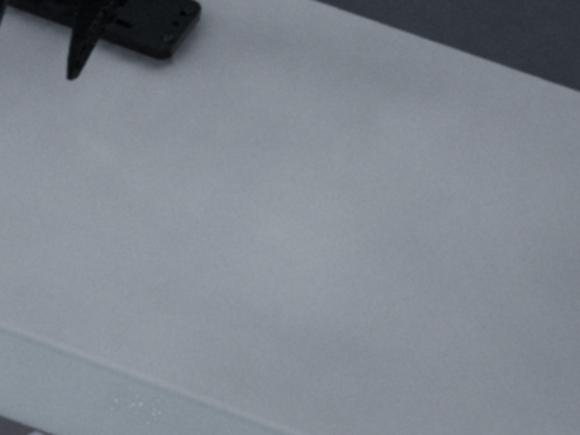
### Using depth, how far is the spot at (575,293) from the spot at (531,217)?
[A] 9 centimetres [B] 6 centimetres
A

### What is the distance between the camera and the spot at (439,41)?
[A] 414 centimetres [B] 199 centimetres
A

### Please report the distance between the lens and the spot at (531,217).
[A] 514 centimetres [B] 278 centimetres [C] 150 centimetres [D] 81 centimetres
B

